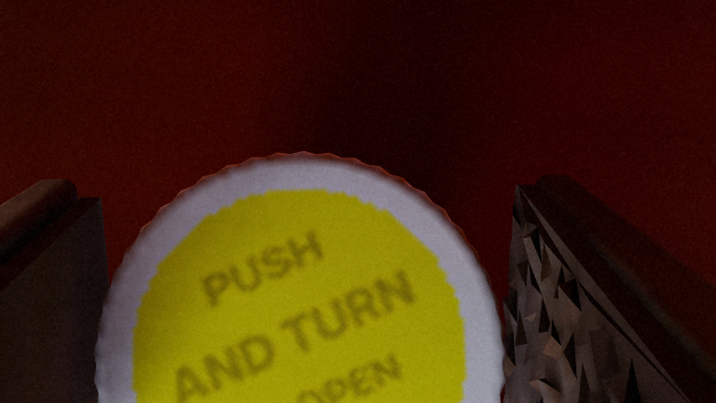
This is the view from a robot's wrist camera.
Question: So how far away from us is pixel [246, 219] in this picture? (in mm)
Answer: 76 mm or so.

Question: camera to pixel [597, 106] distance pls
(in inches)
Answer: It's roughly 7.3 in from the lens.

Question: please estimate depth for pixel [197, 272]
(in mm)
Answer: Estimated at 75 mm.

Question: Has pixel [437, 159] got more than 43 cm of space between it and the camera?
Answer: no

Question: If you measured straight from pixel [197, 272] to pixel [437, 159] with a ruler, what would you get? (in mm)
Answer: 114 mm

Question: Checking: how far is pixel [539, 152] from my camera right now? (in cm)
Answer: About 18.4 cm from the camera.

